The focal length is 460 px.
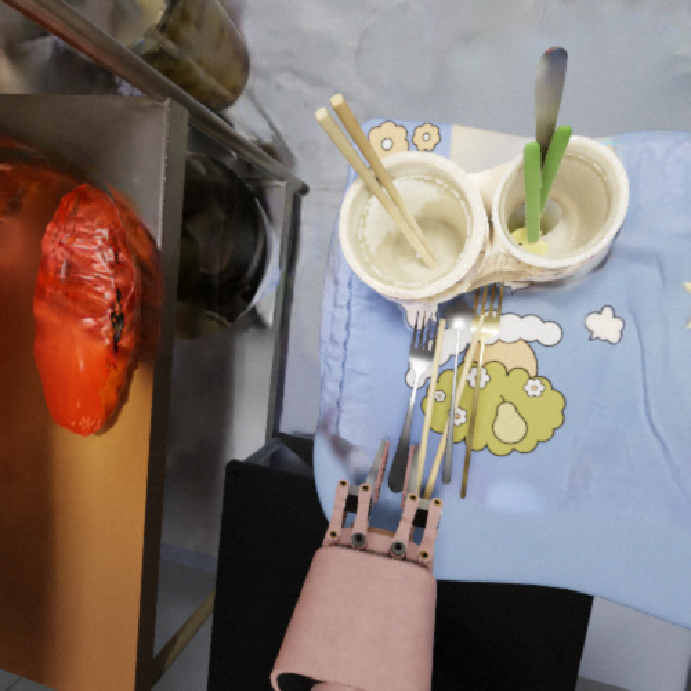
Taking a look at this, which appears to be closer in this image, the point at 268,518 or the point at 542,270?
the point at 542,270

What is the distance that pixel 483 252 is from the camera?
29.8cm

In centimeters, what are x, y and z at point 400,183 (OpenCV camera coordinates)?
(3.9, -11.6, 32.6)

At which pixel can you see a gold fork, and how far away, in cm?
[488, 330], 42.1 cm

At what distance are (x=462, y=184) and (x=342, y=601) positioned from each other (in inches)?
10.25

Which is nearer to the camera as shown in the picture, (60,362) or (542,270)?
(542,270)

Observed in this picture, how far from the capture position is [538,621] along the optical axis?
644mm

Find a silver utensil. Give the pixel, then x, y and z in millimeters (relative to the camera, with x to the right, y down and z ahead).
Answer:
(460, 321), at (108, -23, 427)

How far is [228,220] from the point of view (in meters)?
0.78

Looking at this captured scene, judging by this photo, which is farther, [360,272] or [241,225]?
[241,225]

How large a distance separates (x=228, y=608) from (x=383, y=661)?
628mm

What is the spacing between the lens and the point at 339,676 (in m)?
0.24

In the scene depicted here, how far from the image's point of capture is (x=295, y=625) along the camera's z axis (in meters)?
0.27

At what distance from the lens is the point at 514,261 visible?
31.7 cm

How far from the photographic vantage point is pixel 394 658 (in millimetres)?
253

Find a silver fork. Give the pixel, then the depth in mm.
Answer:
(419, 366), 441 mm

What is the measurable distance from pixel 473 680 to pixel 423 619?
1.777 ft

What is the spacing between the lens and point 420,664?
254 millimetres

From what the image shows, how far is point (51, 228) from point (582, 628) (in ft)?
2.81

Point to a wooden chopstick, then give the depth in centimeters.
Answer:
(330, 131), 22.7 centimeters

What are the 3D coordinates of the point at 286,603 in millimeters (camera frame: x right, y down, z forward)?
(-96, 420, 744)
